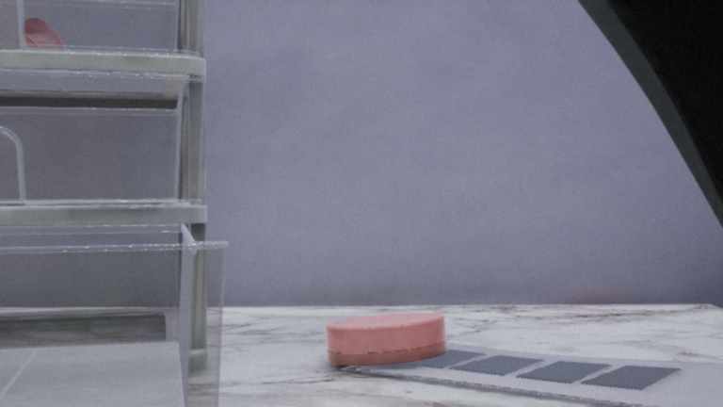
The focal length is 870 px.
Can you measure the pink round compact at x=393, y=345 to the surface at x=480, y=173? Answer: about 25.3 cm
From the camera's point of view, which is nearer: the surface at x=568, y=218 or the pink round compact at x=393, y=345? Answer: the pink round compact at x=393, y=345
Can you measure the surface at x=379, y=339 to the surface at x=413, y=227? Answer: about 23.2 cm
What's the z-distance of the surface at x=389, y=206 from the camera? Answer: about 60.3 cm
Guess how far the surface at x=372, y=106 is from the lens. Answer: about 60.4 cm
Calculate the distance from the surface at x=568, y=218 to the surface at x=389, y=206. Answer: about 12.6 cm
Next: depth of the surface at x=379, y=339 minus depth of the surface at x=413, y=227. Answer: about -22.6 cm
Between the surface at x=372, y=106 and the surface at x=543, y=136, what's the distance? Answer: about 12.2 cm
